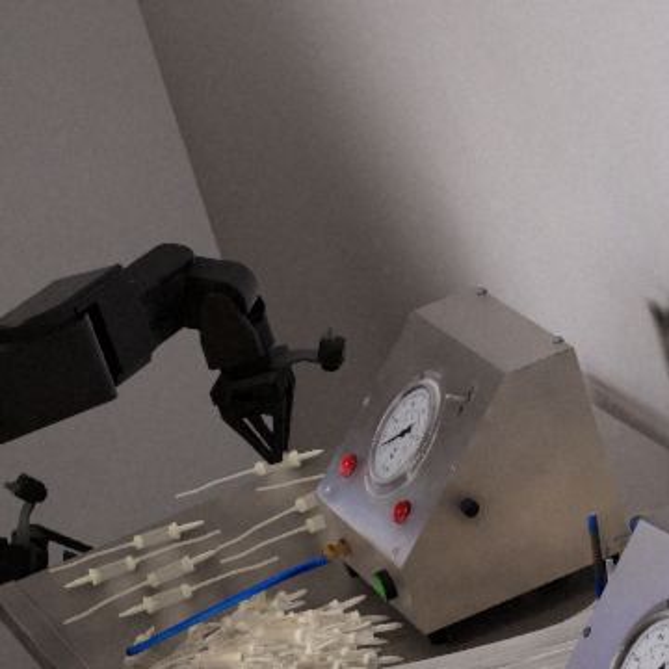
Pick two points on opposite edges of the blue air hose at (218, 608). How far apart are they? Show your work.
Real span ~ 21.6 cm
Edges: (126, 652), (325, 558)
Span in pixels = sqrt((325 - 126)**2 + (652 - 558)**2) = 220 px
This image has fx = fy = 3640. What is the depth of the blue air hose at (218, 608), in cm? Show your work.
Depth = focal length * real span / span in pixels = 3640 * 21.6 / 220 = 357.4 cm
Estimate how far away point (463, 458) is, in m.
3.283
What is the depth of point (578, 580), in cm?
337.9
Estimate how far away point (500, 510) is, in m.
3.308
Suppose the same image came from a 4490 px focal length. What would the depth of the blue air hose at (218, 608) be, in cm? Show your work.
Depth = focal length * real span / span in pixels = 4490 * 21.6 / 220 = 440.8 cm
